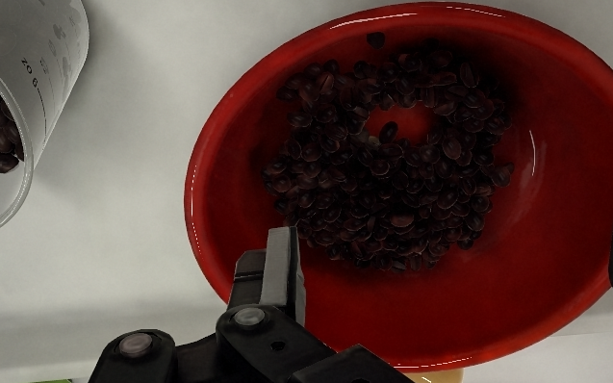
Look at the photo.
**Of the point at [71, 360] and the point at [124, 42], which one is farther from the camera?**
point at [71, 360]

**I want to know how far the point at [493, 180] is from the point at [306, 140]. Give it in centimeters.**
7.8

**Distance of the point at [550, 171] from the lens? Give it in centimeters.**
26.6

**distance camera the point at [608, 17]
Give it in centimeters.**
24.3

